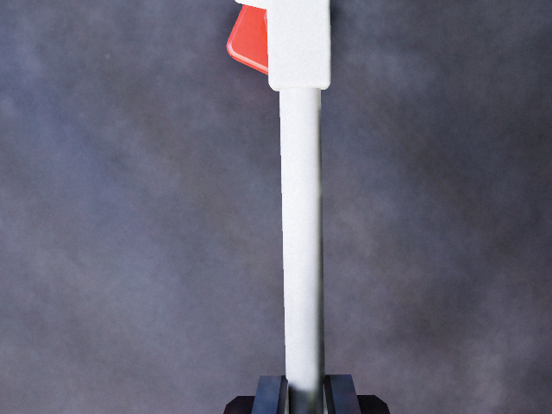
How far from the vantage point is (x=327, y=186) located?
0.211 metres

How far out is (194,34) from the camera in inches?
8.15

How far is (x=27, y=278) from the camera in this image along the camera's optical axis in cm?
21.8

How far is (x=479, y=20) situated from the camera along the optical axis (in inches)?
8.02

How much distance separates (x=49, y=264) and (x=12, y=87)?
2.30 inches

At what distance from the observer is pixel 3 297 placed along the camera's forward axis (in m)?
0.219

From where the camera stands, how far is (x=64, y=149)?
213mm

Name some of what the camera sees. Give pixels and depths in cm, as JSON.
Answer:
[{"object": "white stick", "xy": [304, 34], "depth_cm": 13.5}]

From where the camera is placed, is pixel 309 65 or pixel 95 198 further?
pixel 95 198

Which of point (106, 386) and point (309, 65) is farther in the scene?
point (106, 386)

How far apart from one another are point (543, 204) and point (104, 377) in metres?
0.155

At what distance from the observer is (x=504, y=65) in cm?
20.5

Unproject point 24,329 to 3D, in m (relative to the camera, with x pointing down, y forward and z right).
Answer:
(0.041, 0.220, -0.084)

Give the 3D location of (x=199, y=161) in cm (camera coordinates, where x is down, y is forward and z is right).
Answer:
(-1.5, 21.2, -2.5)

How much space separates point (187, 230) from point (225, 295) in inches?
0.97

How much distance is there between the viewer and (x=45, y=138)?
212mm

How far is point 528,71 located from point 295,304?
11.5 cm
